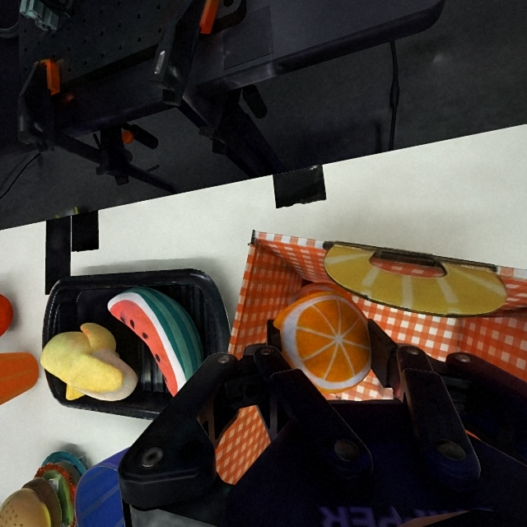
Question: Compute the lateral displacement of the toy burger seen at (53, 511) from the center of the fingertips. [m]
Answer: 0.262 m left

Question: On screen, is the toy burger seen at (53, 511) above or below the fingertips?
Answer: below

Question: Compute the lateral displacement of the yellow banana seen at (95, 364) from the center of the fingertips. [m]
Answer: 0.200 m left

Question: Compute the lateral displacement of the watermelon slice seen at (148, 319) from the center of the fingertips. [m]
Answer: 0.144 m left

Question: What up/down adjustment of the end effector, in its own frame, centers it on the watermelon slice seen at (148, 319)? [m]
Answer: 0.028 m down

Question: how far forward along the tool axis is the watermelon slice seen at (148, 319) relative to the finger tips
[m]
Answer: 0.080 m

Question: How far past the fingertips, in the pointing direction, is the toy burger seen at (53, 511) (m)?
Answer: 0.073 m

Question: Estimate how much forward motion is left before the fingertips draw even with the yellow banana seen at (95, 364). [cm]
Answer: 8.0 cm

